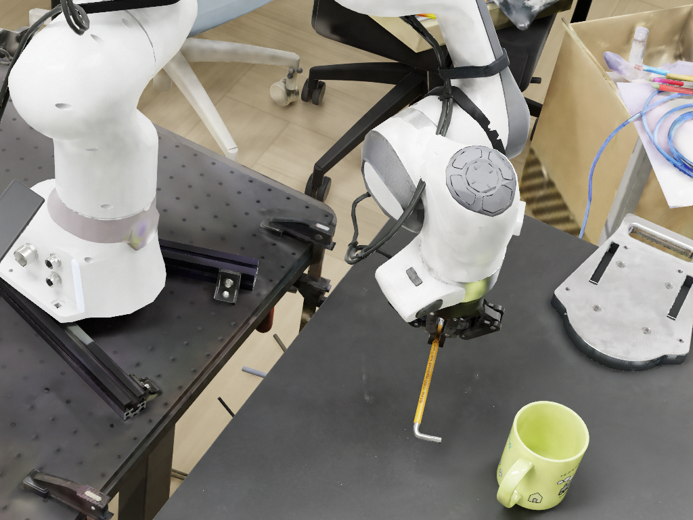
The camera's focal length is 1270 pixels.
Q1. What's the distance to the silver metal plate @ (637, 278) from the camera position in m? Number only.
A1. 1.73

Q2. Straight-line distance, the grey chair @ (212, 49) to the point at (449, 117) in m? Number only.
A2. 1.81

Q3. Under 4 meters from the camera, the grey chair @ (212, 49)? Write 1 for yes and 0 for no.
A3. 1

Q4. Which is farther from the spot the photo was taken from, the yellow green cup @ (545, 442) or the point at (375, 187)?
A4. yellow green cup @ (545, 442)

